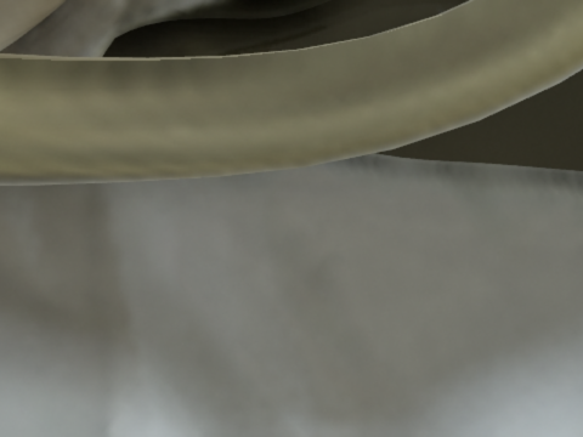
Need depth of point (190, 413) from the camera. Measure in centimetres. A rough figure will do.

10

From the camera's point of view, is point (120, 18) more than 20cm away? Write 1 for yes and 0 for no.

0

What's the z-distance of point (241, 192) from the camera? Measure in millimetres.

107

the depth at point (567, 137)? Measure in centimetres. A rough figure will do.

14

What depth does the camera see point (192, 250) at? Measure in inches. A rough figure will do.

4

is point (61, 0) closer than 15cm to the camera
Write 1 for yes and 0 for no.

1

